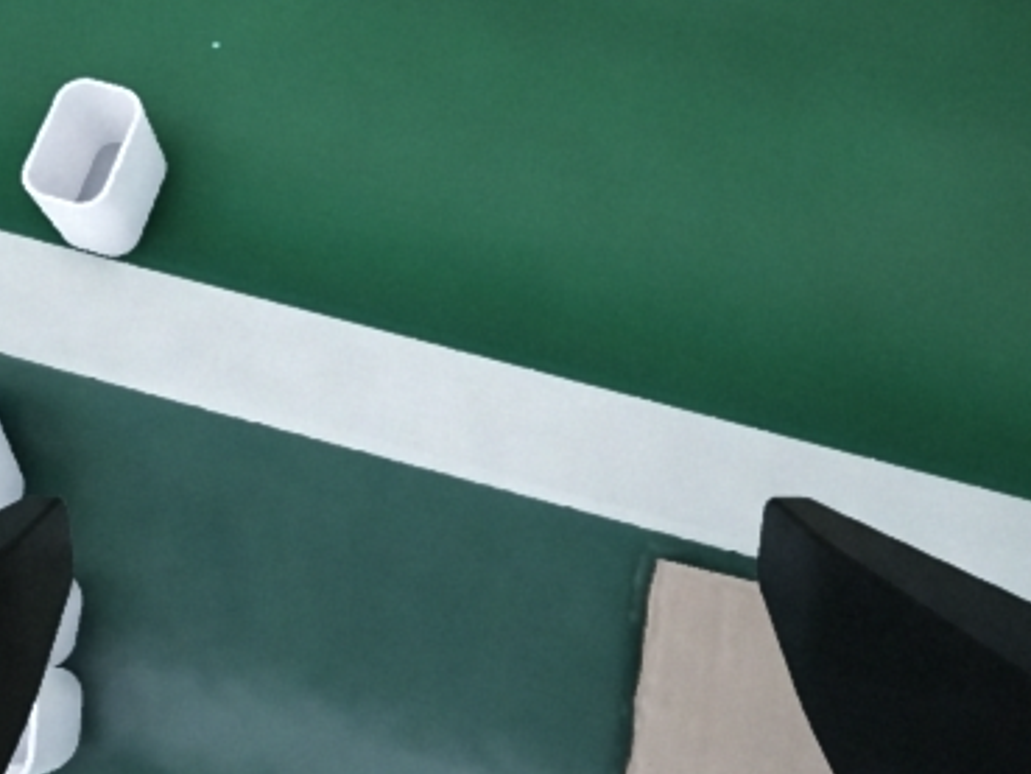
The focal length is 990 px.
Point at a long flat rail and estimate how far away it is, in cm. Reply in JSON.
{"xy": [107, 303], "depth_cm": 32.8}
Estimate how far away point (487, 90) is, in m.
0.361
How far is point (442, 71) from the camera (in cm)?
36.3
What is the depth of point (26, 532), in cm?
9.3
